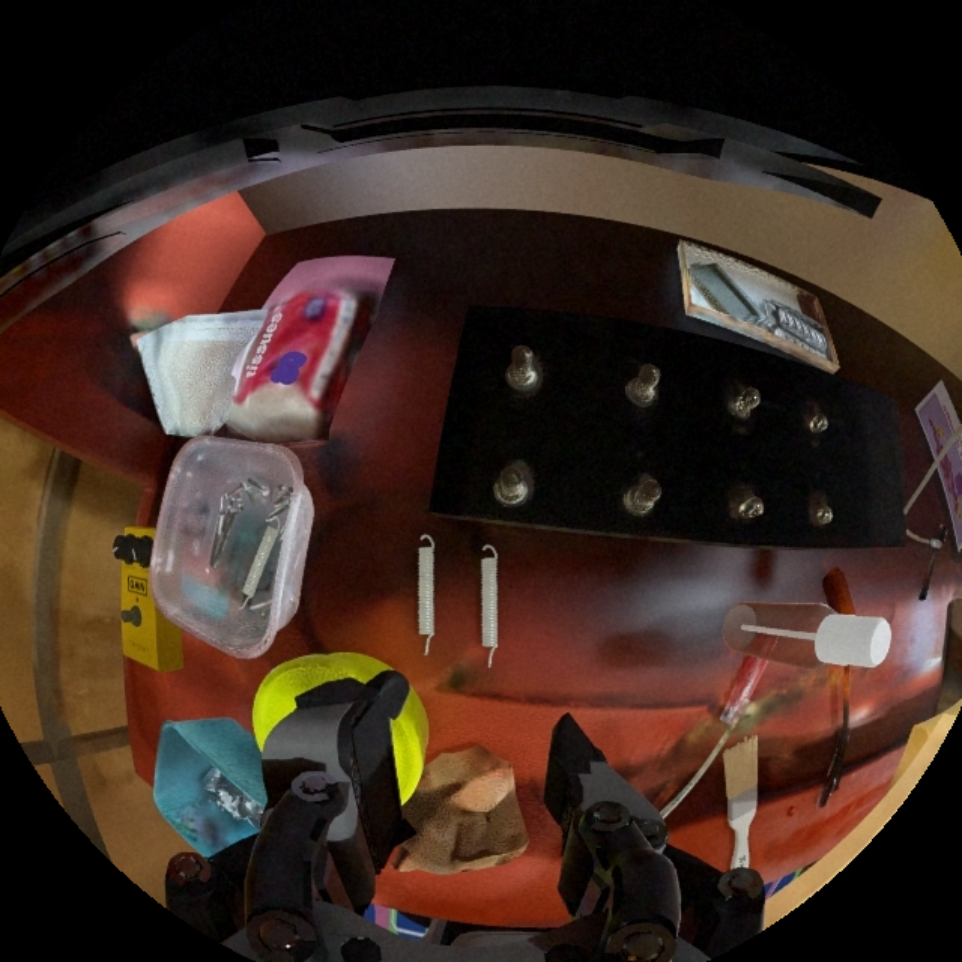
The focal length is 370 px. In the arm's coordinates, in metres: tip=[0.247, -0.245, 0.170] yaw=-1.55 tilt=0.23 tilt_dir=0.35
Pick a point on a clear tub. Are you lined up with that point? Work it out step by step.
Clear tub: pixel (208, 606)
Where the gripper would land: (491, 671)
Offset right in the image ≈ -0.187 m
Offset up in the image ≈ 0.021 m
Image right, in the arm's axes = (cos(yaw), sin(yaw)) = (cos(-1.55), sin(-1.55)) = (0.021, -1.000)
Image up, in the arm's axes = (-sin(yaw), cos(yaw)) = (1.000, 0.021)
Move = offset right * image right + offset up * image up = -0.187 * (0.021, -1.000) + 0.021 * (1.000, 0.021) = (0.017, 0.187) m
Goal = tip + move = (0.247, -0.245) + (0.017, 0.187) = (0.264, -0.058) m
Distance to move = sqrt(0.017^2 + 0.187^2) = 0.188 m
Lined up (within 0.02 m)? 0.188 >= 0.02, so no
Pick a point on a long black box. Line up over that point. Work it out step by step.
Long black box: pixel (696, 405)
Where the gripper would land: (491, 671)
Offset right in the image ≈ 0.118 m
Offset up in the image ≈ 0.142 m
Image right, in the arm's axes = (cos(yaw), sin(yaw)) = (cos(-1.55), sin(-1.55)) = (0.021, -1.000)
Image up, in the arm's axes = (-sin(yaw), cos(yaw)) = (1.000, 0.021)
Move = offset right * image right + offset up * image up = 0.118 * (0.021, -1.000) + 0.142 * (1.000, 0.021) = (0.144, -0.115) m
Goal = tip + move = (0.247, -0.245) + (0.144, -0.115) = (0.391, -0.360) m
Distance to move = sqrt(0.144^2 + (-0.115)^2) = 0.184 m
Already lined up (within 0.02 m)? 0.184 >= 0.02, so no
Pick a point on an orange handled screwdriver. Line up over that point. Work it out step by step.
Orange handled screwdriver: pixel (850, 666)
Where the gripper would land: (491, 671)
Offset right in the image ≈ 0.262 m
Offset up in the image ≈ -0.038 m
Image right, in the arm's axes = (cos(yaw), sin(yaw)) = (cos(-1.55), sin(-1.55)) = (0.021, -1.000)
Image up, in the arm's axes = (-sin(yaw), cos(yaw)) = (1.000, 0.021)
Move = offset right * image right + offset up * image up = 0.262 * (0.021, -1.000) + (-0.038) * (1.000, 0.021) = (-0.032, -0.263) m
Goal = tip + move = (0.247, -0.245) + (-0.032, -0.263) = (0.215, -0.508) m
Distance to move = sqrt((-0.032)^2 + (-0.263)^2) = 0.265 m
Already lined up (within 0.02 m)? 0.265 >= 0.02, so no
